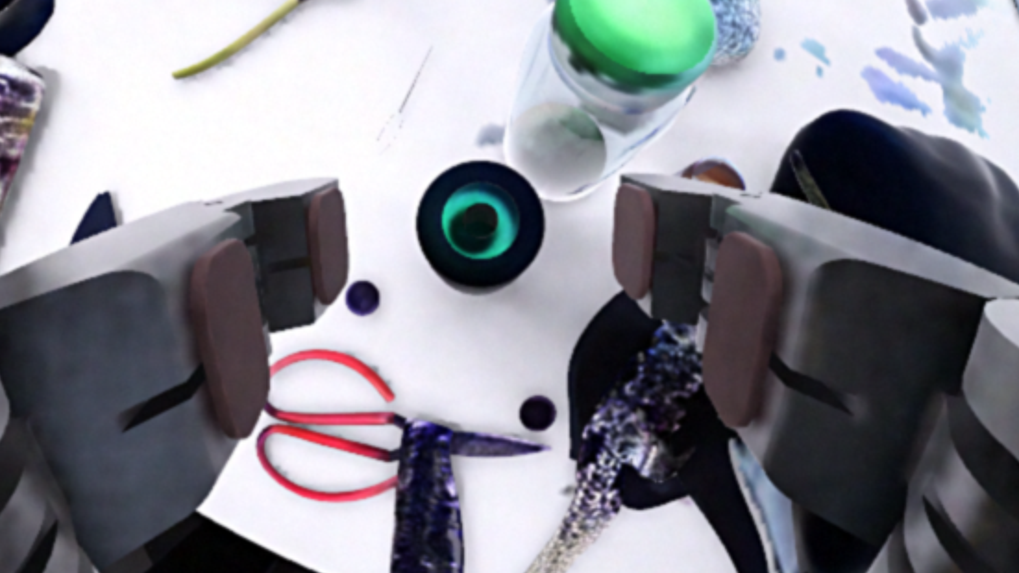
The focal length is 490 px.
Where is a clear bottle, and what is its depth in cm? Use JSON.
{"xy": [592, 148], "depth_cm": 17.1}
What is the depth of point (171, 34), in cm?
28.2
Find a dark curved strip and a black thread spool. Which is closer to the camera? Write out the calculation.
Dark curved strip: at (429, 518), depth ≈ 27.6 cm
Black thread spool: at (468, 198), depth ≈ 16.9 cm
Compare the depths: 16.9 < 27.6
Closer: black thread spool
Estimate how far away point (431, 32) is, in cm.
28.6
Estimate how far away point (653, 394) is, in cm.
27.5
